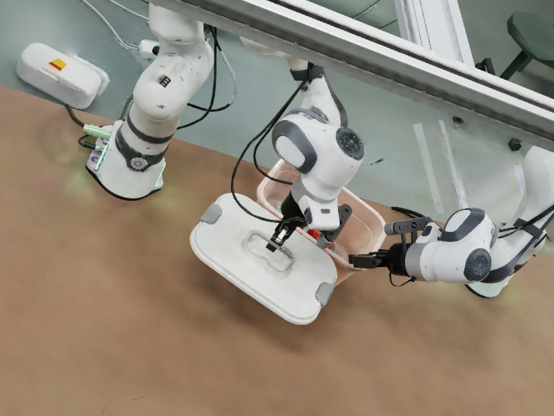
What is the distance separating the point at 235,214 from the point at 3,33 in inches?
68.99

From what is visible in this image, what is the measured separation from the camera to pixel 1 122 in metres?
2.092

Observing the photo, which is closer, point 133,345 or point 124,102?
point 133,345

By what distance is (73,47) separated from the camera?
3459 millimetres

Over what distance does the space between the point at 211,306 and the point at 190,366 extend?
0.176 m

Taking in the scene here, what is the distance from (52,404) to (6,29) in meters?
2.034

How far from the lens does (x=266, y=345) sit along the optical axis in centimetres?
203.0

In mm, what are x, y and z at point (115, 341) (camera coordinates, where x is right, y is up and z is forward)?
(-337, -278, 1860)

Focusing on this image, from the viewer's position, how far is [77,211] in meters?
2.029

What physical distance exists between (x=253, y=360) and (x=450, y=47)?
1379mm

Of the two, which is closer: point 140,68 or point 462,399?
point 462,399

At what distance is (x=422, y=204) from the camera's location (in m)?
3.839

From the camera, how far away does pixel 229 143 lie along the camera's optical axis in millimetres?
3523

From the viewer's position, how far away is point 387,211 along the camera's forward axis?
2.531 m

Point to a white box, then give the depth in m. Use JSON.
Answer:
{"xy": [64, 76], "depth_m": 3.208}

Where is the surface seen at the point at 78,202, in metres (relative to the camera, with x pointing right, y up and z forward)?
(-0.453, 0.012, 2.045)

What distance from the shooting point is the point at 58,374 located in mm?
1752

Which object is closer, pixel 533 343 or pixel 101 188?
pixel 101 188
